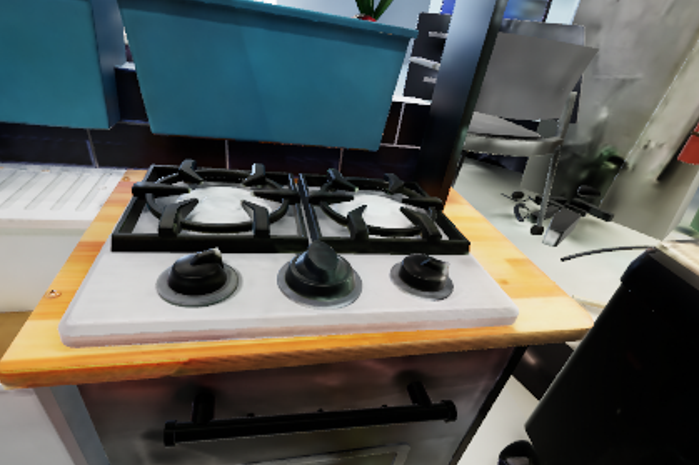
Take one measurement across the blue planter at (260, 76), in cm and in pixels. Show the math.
True size ≈ 23.9 cm
Edge pixels: (131, 54), (392, 99)
Apparent size = √((392 - 131)² + (99 - 54)²) = 265 px
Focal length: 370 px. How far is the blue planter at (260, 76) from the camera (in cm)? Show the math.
Distance from the camera = focal length · true size / apparent size = 370 · 23.9 / 265 = 33.4 cm
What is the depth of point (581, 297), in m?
1.36
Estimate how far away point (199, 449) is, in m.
0.30
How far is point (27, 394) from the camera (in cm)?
19.9
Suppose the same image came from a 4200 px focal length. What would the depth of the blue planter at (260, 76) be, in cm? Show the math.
Distance from the camera = focal length · true size / apparent size = 4200 · 23.9 / 265 = 378.8 cm
